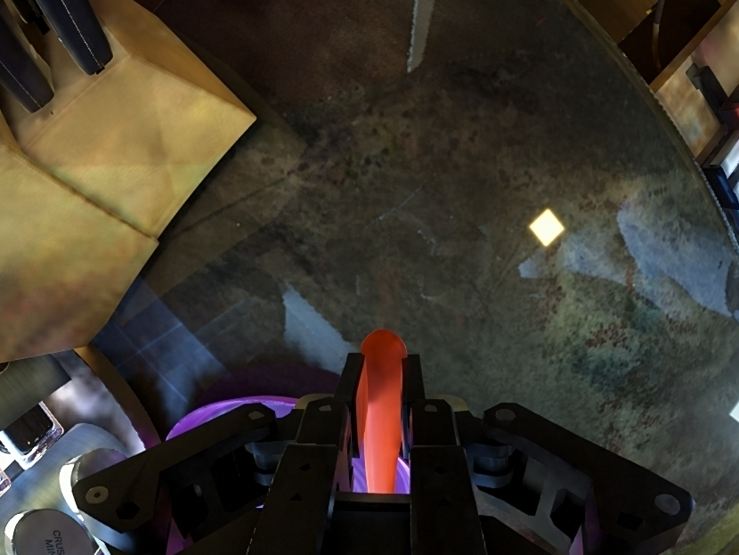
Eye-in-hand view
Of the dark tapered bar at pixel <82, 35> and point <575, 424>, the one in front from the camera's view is the dark tapered bar at pixel <82, 35>.
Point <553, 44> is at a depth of seventeen centimetres.
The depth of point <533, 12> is sixteen centimetres.
